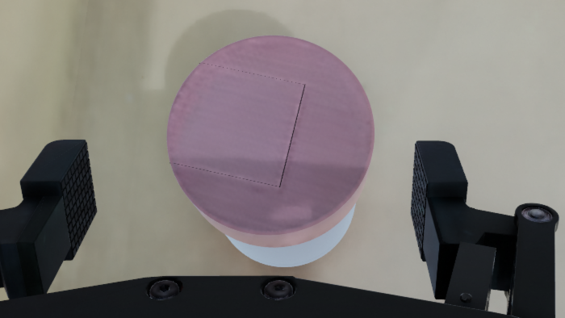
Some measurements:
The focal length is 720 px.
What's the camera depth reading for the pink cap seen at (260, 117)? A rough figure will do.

17 centimeters.

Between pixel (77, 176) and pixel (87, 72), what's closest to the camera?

Pixel (77, 176).

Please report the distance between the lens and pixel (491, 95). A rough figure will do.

26 centimeters.

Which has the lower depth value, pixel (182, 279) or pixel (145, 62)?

Pixel (182, 279).

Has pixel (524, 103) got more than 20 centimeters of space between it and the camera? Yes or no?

Yes.

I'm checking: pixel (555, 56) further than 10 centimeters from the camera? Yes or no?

Yes.

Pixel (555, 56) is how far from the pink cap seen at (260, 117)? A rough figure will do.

14 centimeters.

